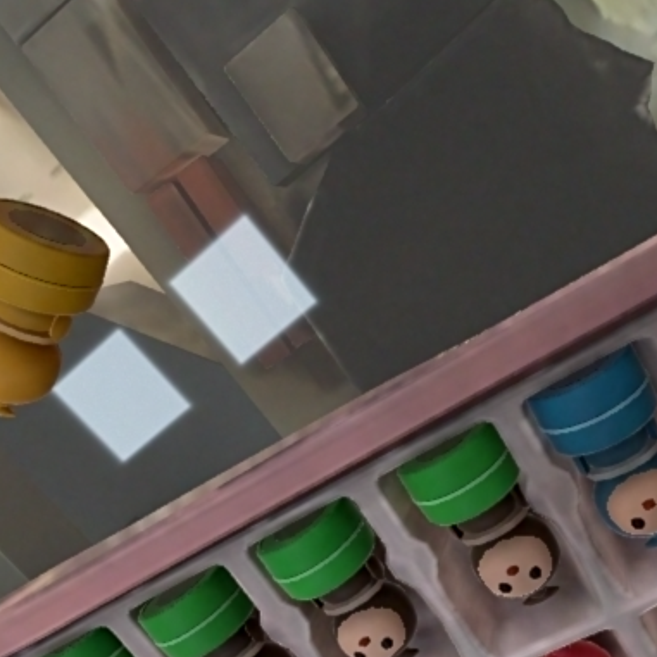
The vector from the surface at (542,561) to the green stamp seen at (380,604) has a length of 36 millimetres.
The surface at (28,381) and the surface at (447,459) sit about 84 millimetres from each other.
The camera depth at the green stamp seen at (380,604) is 131 millimetres.
